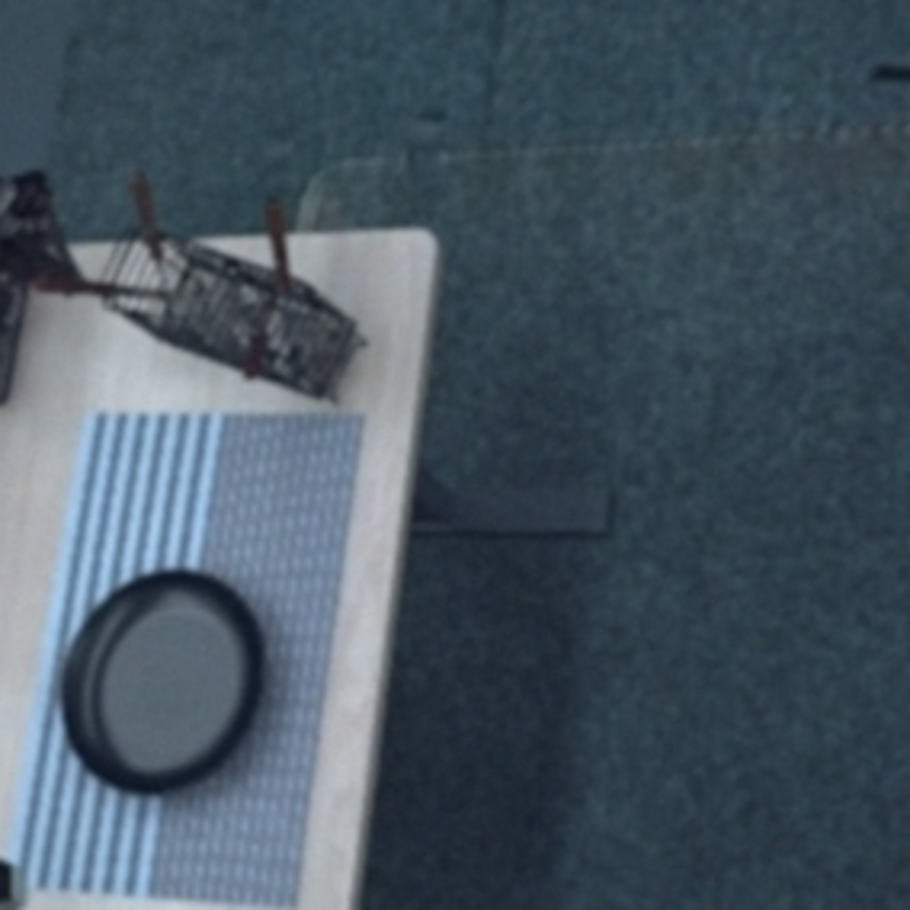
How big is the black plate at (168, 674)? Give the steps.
Physical size ≈ 20.9 cm
Opposite edges: (110, 787), (216, 576)
Size in the image = √((216 - 110)² + (787 - 576)²) = 236 px
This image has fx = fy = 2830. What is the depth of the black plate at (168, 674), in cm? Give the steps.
Depth = focal length × physical size / size in the image = 2830 × 20.9 / 236 = 250.6 cm
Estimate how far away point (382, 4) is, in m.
3.547
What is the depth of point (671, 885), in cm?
297.5
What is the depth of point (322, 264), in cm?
264.4
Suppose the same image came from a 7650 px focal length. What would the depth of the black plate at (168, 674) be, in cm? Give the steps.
Depth = focal length × physical size / size in the image = 7650 × 20.9 / 236 = 677.5 cm
